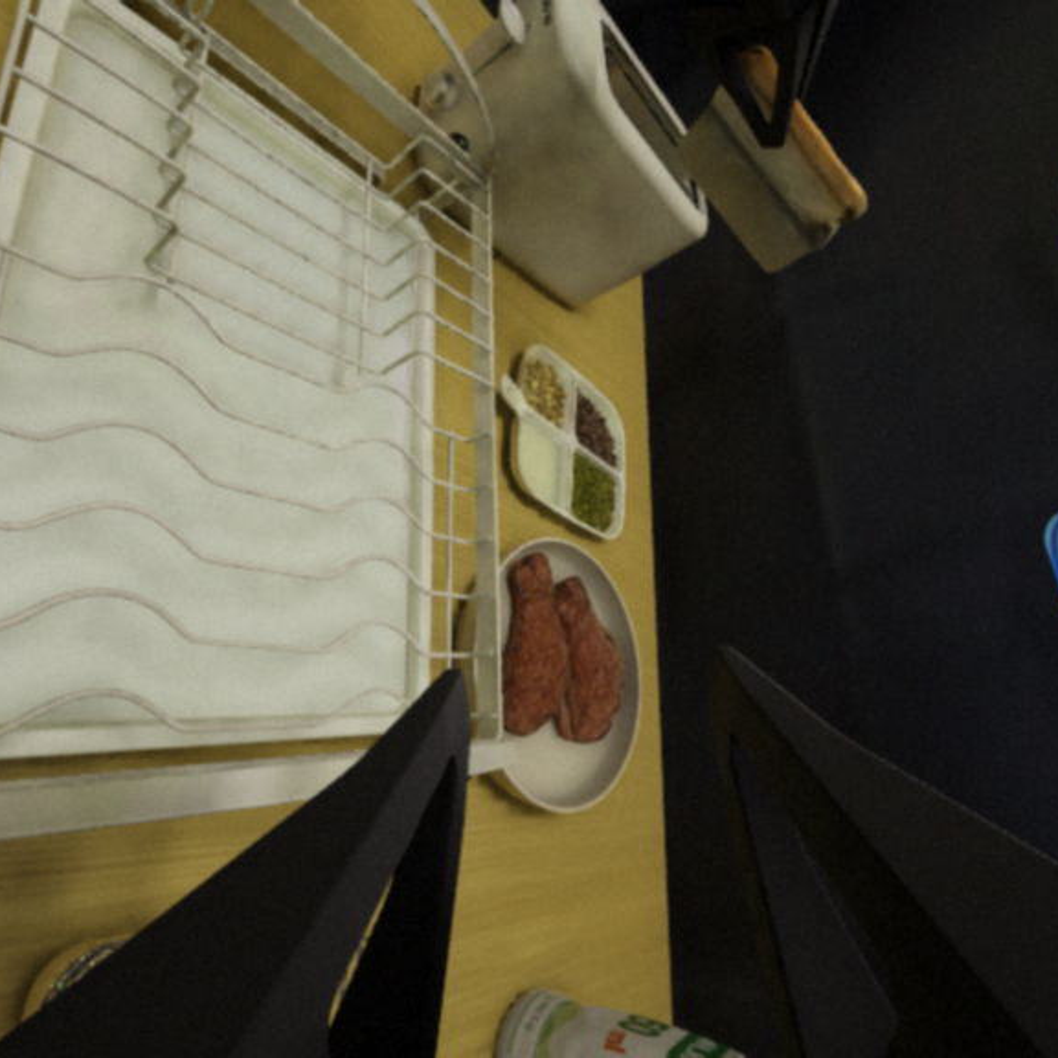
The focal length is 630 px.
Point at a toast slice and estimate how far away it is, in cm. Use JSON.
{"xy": [761, 201], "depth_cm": 42.4}
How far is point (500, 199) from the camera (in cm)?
52.9
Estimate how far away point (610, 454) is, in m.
0.66
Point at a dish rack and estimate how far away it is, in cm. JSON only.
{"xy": [452, 153], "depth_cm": 44.3}
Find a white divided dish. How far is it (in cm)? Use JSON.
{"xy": [546, 482], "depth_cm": 57.6}
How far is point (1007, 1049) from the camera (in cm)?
4.0
